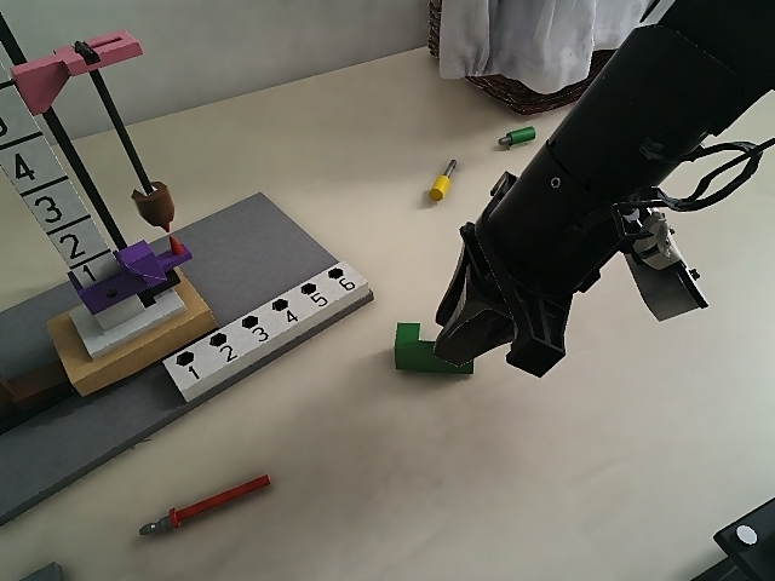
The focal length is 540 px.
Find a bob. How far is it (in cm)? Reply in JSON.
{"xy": [162, 207], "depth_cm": 35.8}
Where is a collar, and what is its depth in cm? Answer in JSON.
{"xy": [133, 259], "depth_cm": 34.5}
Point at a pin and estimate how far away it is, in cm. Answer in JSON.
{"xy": [445, 183], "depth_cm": 53.0}
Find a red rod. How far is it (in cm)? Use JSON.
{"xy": [234, 493], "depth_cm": 33.0}
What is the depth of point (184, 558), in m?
0.312
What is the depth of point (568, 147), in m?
0.257
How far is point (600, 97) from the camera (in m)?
0.245
